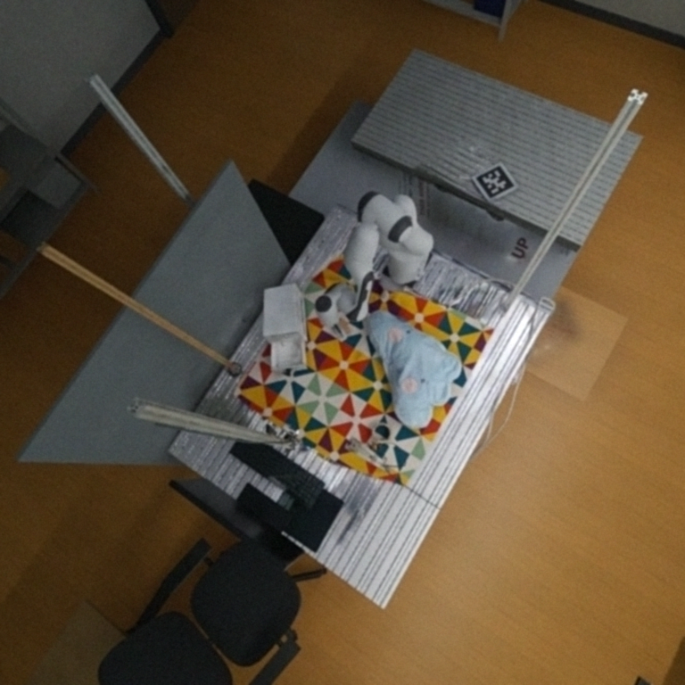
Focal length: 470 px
Prompt: Please give distance of the keyboard at (x=304, y=491) from the white drawer cabinet at (x=276, y=319).
Response: 78 centimeters

Prompt: What is the depth value of the white drawer cabinet at (x=276, y=319)?
Response: 214 centimeters

Prompt: How far into the scene is the keyboard at (x=304, y=491), counting from the camera?
Response: 210 centimeters

Prompt: how far apart pixel (x=262, y=351) and pixel (x=53, y=646)
Response: 160 centimeters

Prompt: I'm wondering how far the light blue plush at (x=423, y=359) is from pixel (x=338, y=198).
Response: 129 centimeters

